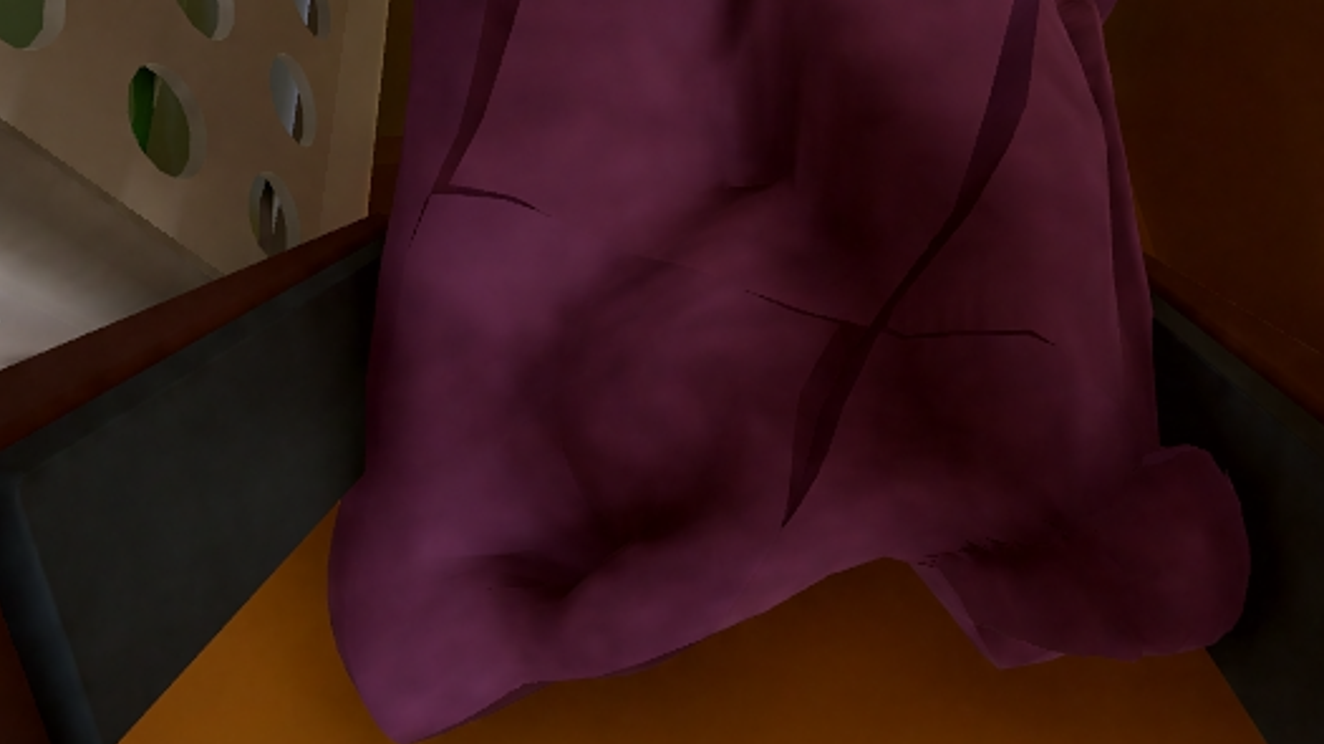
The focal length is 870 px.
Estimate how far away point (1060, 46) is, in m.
0.072
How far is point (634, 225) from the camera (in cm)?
7.5
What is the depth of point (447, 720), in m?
0.093
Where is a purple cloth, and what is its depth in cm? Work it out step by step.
Location: (636, 94)
Endpoints: (381, 267), (1129, 182)
Size in pixels = √((1129 − 381)² + (267 − 182)²) = 753 px
Real size ≈ 6.6 cm
Distance = focal length × real size / size in pixels = 870 × 6.6 / 753 = 7.6 cm
